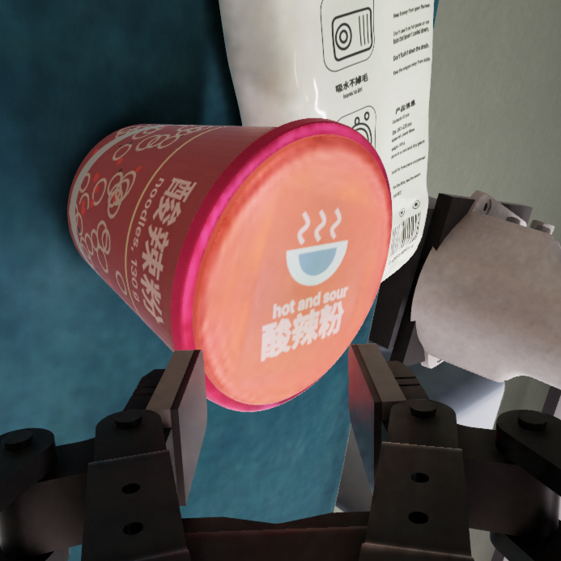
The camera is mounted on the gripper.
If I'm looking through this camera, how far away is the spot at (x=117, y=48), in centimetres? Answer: 27.7 centimetres
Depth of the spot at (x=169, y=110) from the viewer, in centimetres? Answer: 30.8 centimetres
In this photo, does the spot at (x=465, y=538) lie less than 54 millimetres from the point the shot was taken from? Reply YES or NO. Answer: NO
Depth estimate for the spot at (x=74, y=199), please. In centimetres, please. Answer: 27.6 centimetres
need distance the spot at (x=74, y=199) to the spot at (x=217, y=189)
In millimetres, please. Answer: 110 millimetres
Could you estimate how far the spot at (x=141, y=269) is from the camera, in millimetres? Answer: 225 millimetres
